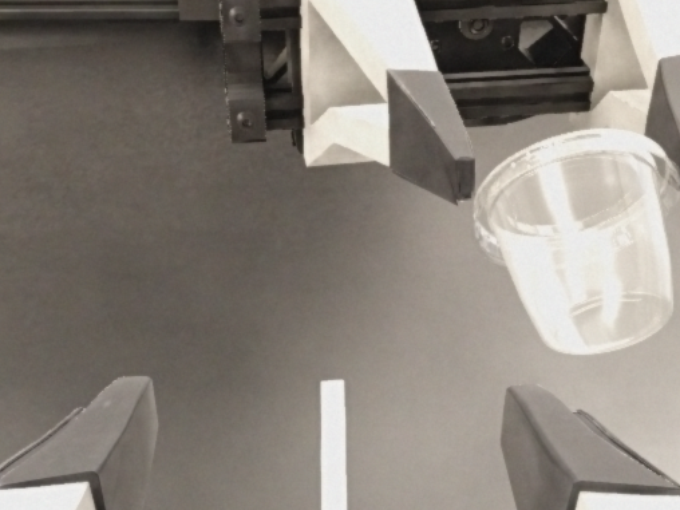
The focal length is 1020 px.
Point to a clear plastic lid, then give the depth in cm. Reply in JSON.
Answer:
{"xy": [668, 197], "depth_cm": 23.0}

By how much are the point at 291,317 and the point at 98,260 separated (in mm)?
102

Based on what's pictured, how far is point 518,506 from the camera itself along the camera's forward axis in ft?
0.447

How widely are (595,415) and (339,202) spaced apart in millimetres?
180

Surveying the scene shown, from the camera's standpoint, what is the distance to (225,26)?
268 millimetres

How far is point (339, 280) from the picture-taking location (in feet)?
1.566

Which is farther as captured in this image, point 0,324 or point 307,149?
point 0,324

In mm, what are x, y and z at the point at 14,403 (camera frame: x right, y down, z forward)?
(-134, 61, 415)

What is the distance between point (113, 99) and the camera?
607mm

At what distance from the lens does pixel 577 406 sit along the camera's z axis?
16.34 inches

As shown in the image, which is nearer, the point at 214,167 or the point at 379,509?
the point at 379,509

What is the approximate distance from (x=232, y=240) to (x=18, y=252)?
0.340ft

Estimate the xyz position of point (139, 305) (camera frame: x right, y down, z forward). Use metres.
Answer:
(-0.091, 0.023, 0.463)

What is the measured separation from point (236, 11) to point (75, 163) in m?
0.311

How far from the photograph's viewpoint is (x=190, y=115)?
593mm

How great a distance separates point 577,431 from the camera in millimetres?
126

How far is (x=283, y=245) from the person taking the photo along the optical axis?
0.498 metres

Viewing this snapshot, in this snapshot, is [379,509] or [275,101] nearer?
[275,101]
